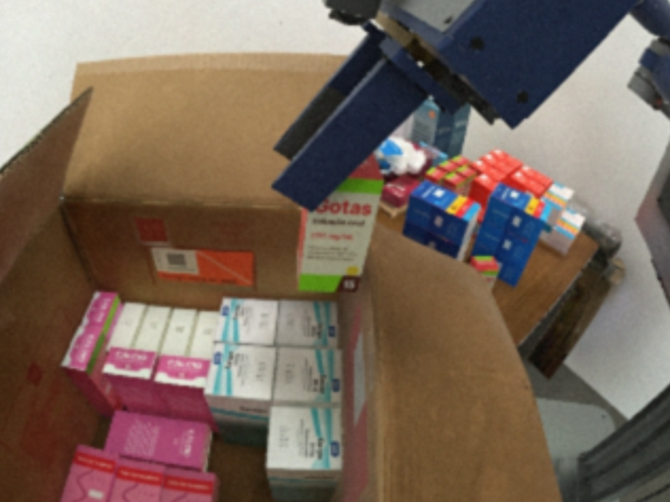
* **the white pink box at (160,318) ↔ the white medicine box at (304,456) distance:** 24.4 cm
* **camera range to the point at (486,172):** 81.8 cm
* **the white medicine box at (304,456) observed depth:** 31.8 cm
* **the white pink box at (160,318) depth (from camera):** 44.8 cm
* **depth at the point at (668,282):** 36.4 cm
